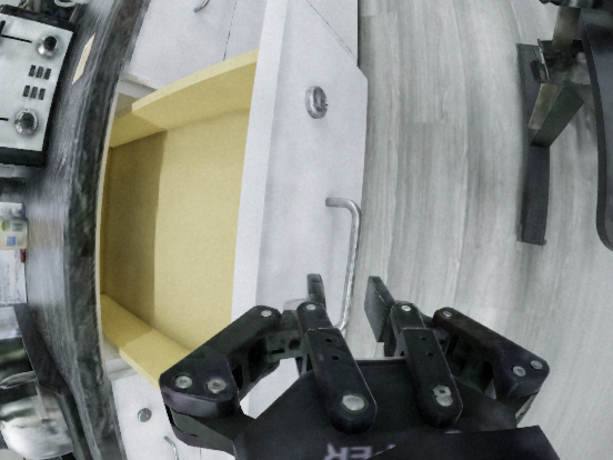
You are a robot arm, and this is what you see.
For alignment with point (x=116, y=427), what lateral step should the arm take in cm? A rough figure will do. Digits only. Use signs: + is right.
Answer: -30
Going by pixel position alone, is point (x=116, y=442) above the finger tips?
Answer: no
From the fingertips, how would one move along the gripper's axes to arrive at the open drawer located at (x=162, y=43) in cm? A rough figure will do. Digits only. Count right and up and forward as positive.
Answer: [-21, 24, 23]
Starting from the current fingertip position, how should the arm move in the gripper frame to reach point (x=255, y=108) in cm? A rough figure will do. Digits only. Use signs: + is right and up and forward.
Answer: [-5, 11, 3]
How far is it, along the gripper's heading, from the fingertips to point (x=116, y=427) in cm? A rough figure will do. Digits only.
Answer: 8
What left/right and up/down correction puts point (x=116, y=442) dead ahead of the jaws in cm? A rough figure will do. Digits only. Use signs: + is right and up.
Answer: [-28, -30]
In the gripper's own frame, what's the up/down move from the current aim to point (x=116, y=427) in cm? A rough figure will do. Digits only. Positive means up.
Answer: -30
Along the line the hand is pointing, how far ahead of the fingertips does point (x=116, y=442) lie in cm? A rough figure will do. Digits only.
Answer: 6
